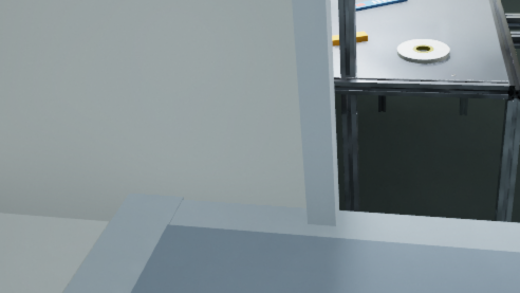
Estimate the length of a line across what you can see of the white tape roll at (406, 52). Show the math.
Actual size ≈ 10.8 cm
Edge pixels: (397, 51), (449, 51)
Apparent size = 449 - 397 = 52 px
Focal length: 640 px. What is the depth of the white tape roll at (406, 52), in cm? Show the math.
Distance from the camera = focal length · actual size / apparent size = 640 · 10.8 / 52 = 132.9 cm
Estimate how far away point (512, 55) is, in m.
1.318
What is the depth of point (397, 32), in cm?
146.5
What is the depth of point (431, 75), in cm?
126.0
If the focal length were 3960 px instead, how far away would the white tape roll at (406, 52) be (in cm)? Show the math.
Distance from the camera = focal length · actual size / apparent size = 3960 · 10.8 / 52 = 822.5 cm
